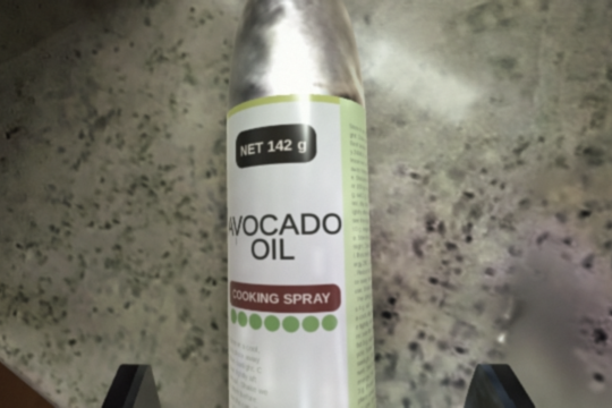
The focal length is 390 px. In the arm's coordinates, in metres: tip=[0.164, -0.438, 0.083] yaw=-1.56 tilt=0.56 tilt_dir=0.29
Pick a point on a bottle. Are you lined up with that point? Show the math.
Bottle: at (278, 180)
Where the gripper would land: (321, 314)
Gap right in the picture ≈ -0.009 m
Gap up in the picture ≈ 0.051 m
Picture right, in the arm's axes = (cos(yaw), sin(yaw)) = (cos(-1.56), sin(-1.56)) = (0.011, -1.000)
Picture up, in the arm's axes = (-sin(yaw), cos(yaw)) = (1.000, 0.011)
Move = gap right × picture right + gap up × picture up = -0.009 × (0.011, -1.000) + 0.051 × (1.000, 0.011) = (0.051, 0.010) m
Target = tip + move = (0.164, -0.438) + (0.051, 0.010) = (0.215, -0.428) m
Length of the move = √(0.051² + 0.010²) = 0.052 m
Lined up (within 0.02 m)? 0.052 ≥ 0.02, so no
